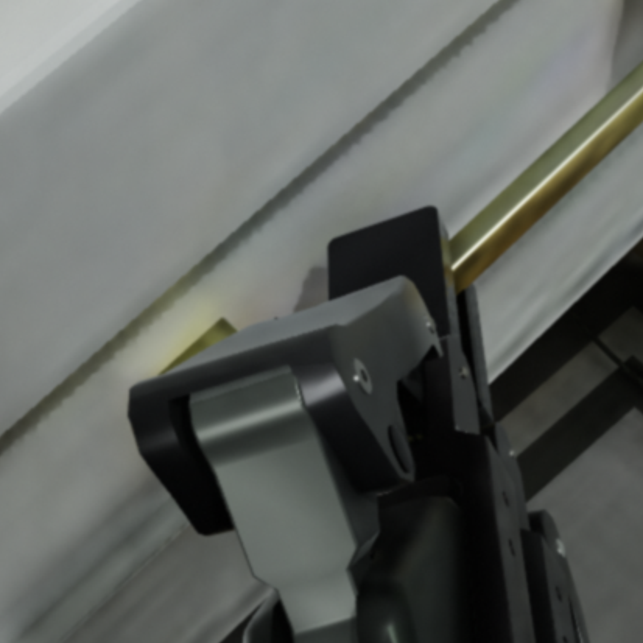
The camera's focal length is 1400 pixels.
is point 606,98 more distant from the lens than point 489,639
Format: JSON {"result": true}
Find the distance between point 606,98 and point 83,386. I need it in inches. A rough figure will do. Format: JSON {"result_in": 4}
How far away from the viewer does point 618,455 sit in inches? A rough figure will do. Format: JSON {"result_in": 42}
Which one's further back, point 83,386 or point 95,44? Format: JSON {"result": "point 83,386"}
